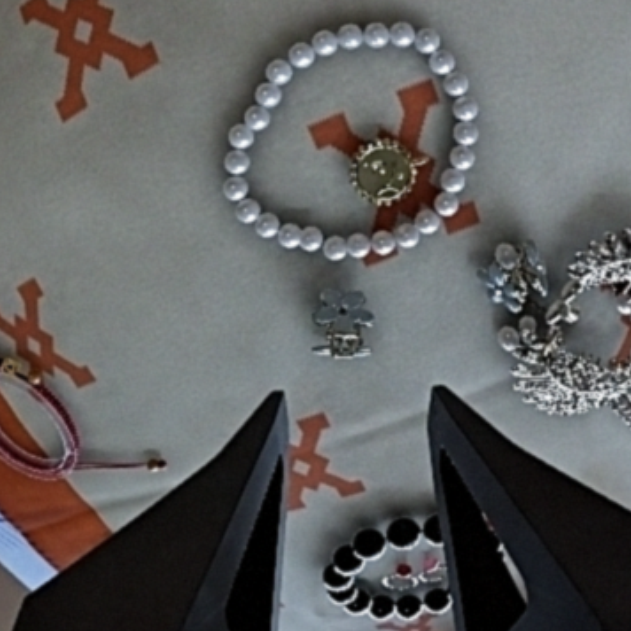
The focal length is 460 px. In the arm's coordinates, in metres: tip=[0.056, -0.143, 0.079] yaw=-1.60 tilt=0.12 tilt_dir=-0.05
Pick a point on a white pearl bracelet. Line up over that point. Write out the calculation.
White pearl bracelet: at (468, 110)
Spot straight below the gripper: (352, 338)
Error right in the picture ≈ 0.034 m
Error up in the picture ≈ 0.067 m
Picture right, in the arm's axes = (cos(yaw), sin(yaw)) = (cos(-1.60), sin(-1.60)) = (-0.029, -1.000)
Picture up, in the arm's axes = (-sin(yaw), cos(yaw)) = (1.000, -0.029)
Move = error right · picture right + error up · picture up = 0.034 · (-0.029, -1.000) + 0.067 · (1.000, -0.029) = (0.066, -0.036) m
Target = tip + move = (0.056, -0.143) + (0.066, -0.036) = (0.122, -0.179) m
Length of the move = √(0.066² + (-0.036)²) = 0.075 m
Already lined up (within 0.02 m)? 0.075 ≥ 0.02, so no
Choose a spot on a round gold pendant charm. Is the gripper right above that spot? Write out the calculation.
Round gold pendant charm: at (389, 163)
Spot straight below the gripper: (352, 338)
Error right in the picture ≈ 0.012 m
Error up in the picture ≈ 0.051 m
Picture right, in the arm's axes = (cos(yaw), sin(yaw)) = (cos(-1.60), sin(-1.60)) = (-0.029, -1.000)
Picture up, in the arm's axes = (-sin(yaw), cos(yaw)) = (1.000, -0.029)
Move = error right · picture right + error up · picture up = 0.012 · (-0.029, -1.000) + 0.051 · (1.000, -0.029) = (0.051, -0.013) m
Target = tip + move = (0.056, -0.143) + (0.051, -0.013) = (0.107, -0.156) m
Length of the move = √(0.051² + (-0.013)²) = 0.053 m
Lined up (within 0.02 m)? 0.053 ≥ 0.02, so no
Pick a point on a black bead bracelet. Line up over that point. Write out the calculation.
Black bead bracelet: at (362, 546)
Spot straight below the gripper: (352, 338)
Error right in the picture ≈ 0.004 m
Error up in the picture ≈ -0.107 m
Picture right, in the arm's axes = (cos(yaw), sin(yaw)) = (cos(-1.60), sin(-1.60)) = (-0.029, -1.000)
Picture up, in the arm's axes = (-sin(yaw), cos(yaw)) = (1.000, -0.029)
Move = error right · picture right + error up · picture up = 0.004 · (-0.029, -1.000) + (-0.107) · (1.000, -0.029) = (-0.107, -0.001) m
Target = tip + move = (0.056, -0.143) + (-0.107, -0.001) = (-0.051, -0.144) m
Length of the move = √((-0.107)² + (-0.001)²) = 0.107 m
Already lined up (within 0.02 m)? 0.107 ≥ 0.02, so no
